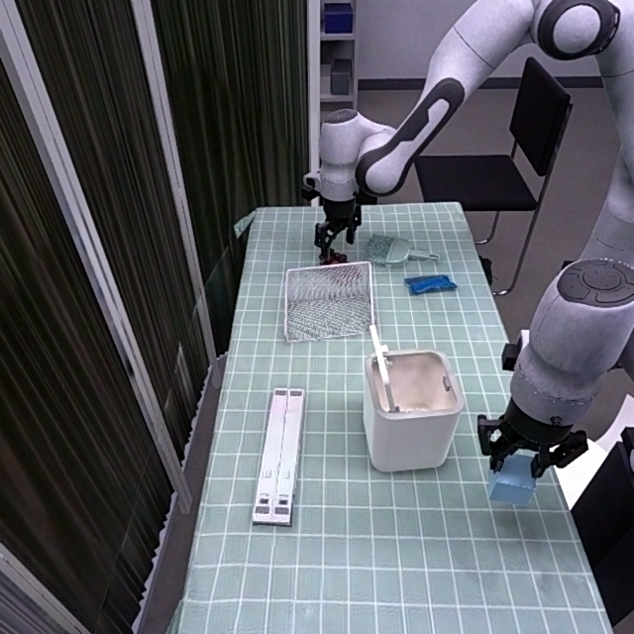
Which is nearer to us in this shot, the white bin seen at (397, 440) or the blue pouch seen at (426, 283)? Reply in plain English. It's the white bin.
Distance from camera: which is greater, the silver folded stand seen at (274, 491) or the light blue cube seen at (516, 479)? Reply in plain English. Looks like the silver folded stand.
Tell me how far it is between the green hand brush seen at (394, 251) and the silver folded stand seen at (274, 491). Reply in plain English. Looks like 73.0 centimetres.
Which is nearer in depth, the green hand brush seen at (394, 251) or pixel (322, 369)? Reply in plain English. Pixel (322, 369), it seems.
